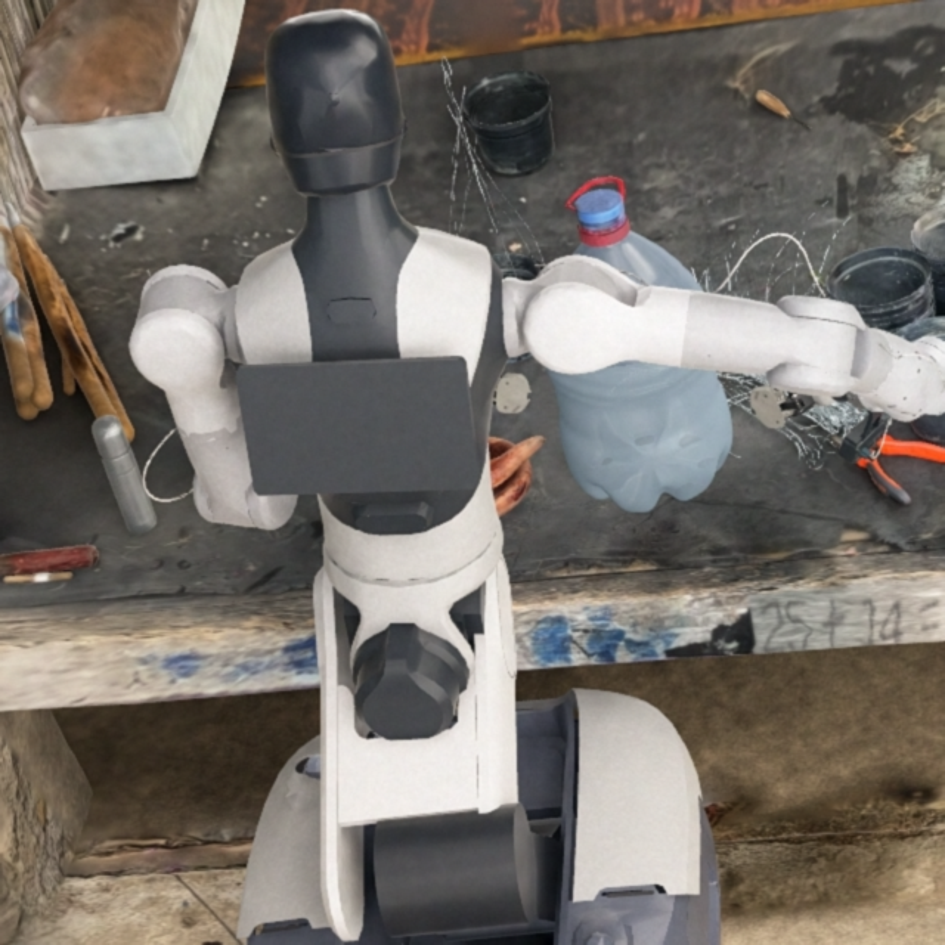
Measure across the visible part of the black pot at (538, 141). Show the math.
True size ≈ 12.0 cm
Opposite edges: (480, 145), (552, 131)
Apparent size = sqrt((552 - 480)^2 + (145 - 131)^2) = 73 px
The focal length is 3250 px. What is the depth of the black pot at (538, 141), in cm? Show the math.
Distance from the camera = focal length * true size / apparent size = 3250 * 12.0 / 73 = 534.2 cm
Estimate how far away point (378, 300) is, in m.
3.777
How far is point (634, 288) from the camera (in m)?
3.901
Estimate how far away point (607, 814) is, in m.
4.208
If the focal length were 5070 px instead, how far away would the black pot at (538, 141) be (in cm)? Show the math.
Distance from the camera = focal length * true size / apparent size = 5070 * 12.0 / 73 = 833.4 cm
